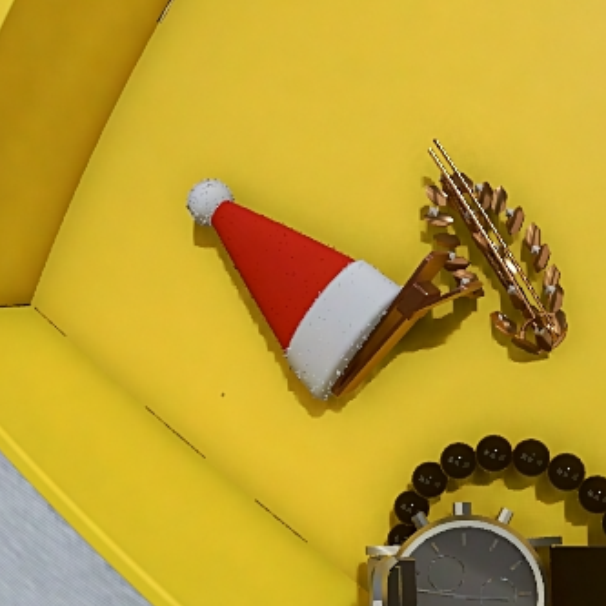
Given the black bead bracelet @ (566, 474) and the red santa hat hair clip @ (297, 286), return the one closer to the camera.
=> black bead bracelet
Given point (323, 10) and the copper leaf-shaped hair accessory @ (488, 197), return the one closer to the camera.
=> copper leaf-shaped hair accessory @ (488, 197)
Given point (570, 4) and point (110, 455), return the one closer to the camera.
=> point (570, 4)
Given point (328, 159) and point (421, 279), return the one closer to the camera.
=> point (421, 279)
